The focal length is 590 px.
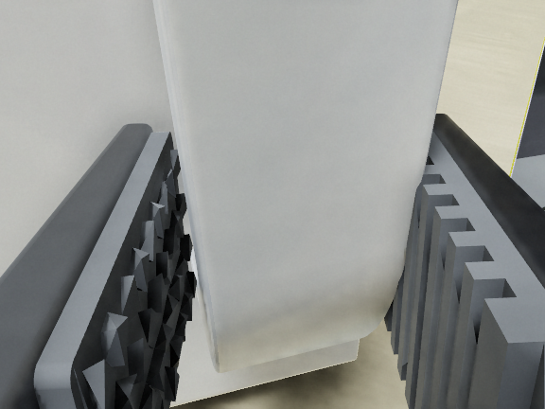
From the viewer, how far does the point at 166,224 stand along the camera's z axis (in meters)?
0.06

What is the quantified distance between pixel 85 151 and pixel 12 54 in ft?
0.05

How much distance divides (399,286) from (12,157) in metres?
0.05

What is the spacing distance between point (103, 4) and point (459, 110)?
0.19 meters

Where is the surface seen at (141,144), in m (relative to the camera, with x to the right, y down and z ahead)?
(-0.013, -0.006, 0.061)

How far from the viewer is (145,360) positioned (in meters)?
0.04

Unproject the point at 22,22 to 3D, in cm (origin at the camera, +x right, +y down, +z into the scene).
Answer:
(-2.9, -2.1, 6.9)

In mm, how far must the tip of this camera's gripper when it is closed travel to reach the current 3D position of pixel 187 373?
67

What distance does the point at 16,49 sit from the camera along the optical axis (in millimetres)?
71

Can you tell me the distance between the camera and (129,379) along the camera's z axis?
0.138 feet

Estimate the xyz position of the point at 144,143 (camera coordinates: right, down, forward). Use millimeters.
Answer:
(-13, -6, 62)

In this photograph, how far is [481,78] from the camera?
25.2cm

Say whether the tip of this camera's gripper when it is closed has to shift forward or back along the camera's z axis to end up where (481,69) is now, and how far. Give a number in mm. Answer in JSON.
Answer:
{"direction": "forward", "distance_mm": 186}

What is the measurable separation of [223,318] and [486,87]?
0.721 feet

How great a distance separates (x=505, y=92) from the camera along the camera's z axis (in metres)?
0.24

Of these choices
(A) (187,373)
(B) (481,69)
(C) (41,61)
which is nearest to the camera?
(C) (41,61)

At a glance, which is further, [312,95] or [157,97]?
[157,97]

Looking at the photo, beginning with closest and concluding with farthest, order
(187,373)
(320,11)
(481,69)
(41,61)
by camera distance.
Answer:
(320,11)
(41,61)
(187,373)
(481,69)

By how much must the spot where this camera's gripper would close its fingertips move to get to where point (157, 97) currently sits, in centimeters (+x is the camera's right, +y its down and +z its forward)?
(-1.7, -1.5, 0.9)

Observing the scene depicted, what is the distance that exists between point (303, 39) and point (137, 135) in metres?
0.03

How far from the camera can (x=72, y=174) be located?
3.33 inches

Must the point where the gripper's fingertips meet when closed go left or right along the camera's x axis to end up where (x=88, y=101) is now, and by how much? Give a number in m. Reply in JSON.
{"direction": "left", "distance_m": 0.026}

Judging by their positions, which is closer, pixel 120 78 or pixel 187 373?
pixel 120 78

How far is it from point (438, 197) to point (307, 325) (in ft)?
0.08

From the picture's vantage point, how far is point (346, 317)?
65mm

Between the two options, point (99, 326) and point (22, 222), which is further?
point (22, 222)

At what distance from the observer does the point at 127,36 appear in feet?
0.24
